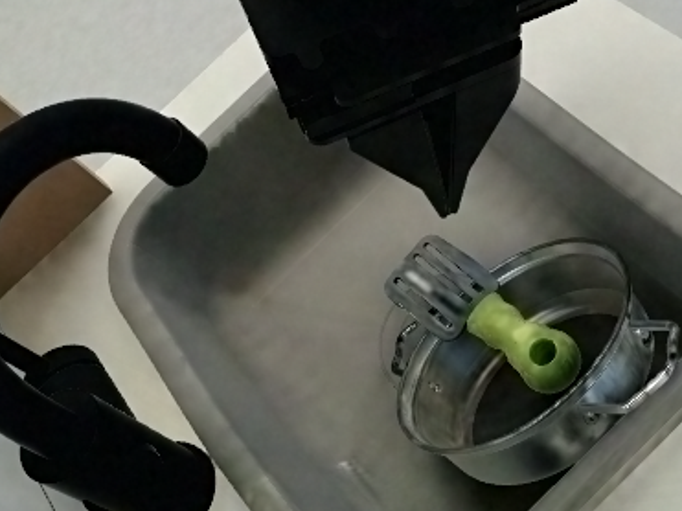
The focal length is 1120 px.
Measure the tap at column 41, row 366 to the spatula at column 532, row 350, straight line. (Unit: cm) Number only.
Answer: 17
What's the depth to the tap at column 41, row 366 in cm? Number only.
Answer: 40
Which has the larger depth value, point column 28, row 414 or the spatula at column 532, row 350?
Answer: spatula at column 532, row 350
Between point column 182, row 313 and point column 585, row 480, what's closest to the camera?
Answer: point column 585, row 480
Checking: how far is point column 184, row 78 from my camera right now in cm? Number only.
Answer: 159
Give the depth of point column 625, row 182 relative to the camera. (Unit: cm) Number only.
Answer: 38
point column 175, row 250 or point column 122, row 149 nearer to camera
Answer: point column 122, row 149
